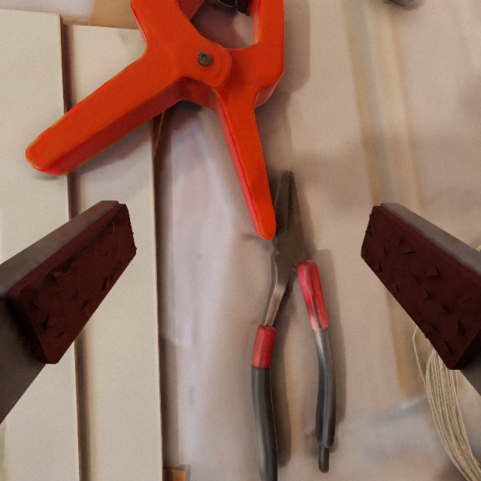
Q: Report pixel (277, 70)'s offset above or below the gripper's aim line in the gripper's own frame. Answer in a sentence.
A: For the arm to point straight at pixel (277, 70), its up/down shift in the gripper's frame is 49 mm up.
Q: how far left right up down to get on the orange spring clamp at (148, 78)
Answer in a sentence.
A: That's 45 mm left and 44 mm up.
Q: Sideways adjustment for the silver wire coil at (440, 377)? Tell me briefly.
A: 123 mm right.
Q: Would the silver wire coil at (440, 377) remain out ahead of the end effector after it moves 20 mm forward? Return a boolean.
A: True
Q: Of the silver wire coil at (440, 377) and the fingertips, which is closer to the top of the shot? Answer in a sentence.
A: The fingertips are nearer the top of the shot than the silver wire coil at (440, 377).
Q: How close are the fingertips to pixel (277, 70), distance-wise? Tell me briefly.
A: 105 mm away.
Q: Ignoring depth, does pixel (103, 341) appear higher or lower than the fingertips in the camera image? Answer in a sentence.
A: In the camera image, pixel (103, 341) appears lower than the fingertips.
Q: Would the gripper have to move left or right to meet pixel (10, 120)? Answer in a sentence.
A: The answer is left.
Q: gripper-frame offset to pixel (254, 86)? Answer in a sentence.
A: Shift 4 mm right, 41 mm up and 83 mm forward.
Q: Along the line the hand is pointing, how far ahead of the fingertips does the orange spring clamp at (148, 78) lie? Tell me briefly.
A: Close to 70 mm.
